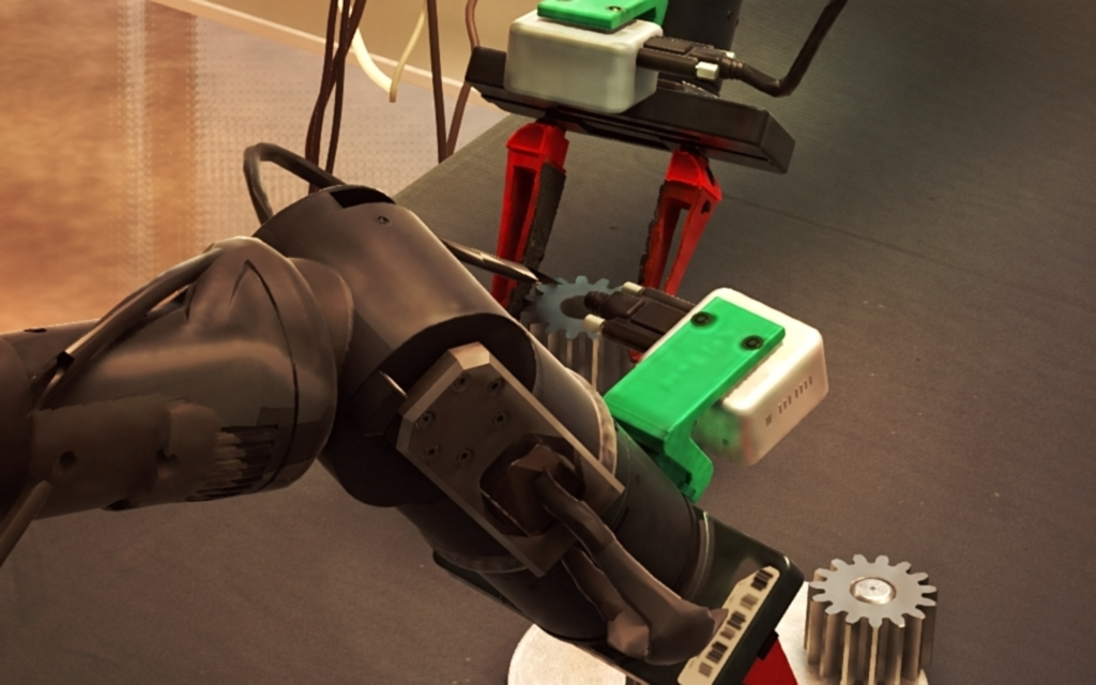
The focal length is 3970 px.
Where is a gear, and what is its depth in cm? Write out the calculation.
Location: (866, 641)
Endpoints: (805, 616), (934, 625)
Apparent size = √((934 - 805)² + (625 - 616)²) = 129 px
Real size ≈ 4.2 cm
Distance = focal length · real size / apparent size = 3970 · 4.2 / 129 = 129.3 cm
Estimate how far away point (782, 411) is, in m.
1.16
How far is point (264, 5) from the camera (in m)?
2.80
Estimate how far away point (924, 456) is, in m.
1.43
